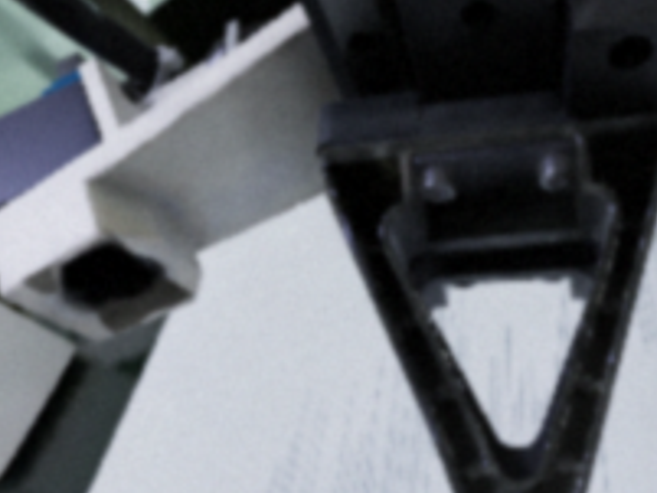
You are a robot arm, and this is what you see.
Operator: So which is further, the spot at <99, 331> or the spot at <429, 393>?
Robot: the spot at <99, 331>
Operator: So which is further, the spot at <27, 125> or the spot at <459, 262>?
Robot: the spot at <27, 125>
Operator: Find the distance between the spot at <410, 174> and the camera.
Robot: 10.9 centimeters
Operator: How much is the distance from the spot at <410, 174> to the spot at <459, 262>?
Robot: 3.0 centimeters
